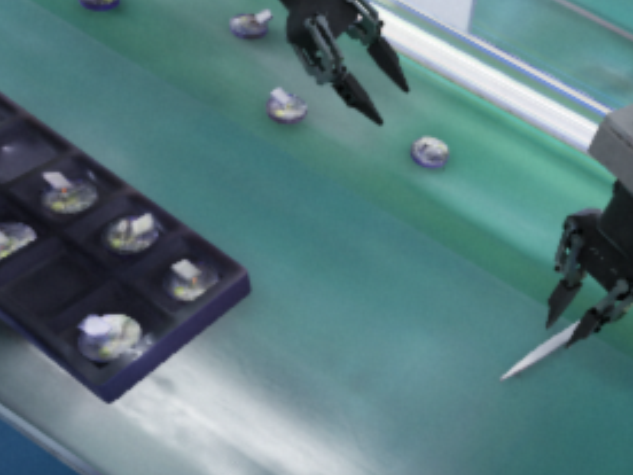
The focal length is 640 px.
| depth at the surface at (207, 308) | 0.565 meters |
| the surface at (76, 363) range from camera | 0.532 meters |
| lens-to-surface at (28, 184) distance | 0.656 meters |
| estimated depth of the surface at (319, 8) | 0.649 meters |
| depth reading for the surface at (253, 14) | 0.856 meters |
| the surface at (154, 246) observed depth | 0.601 meters |
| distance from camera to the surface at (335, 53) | 0.642 meters |
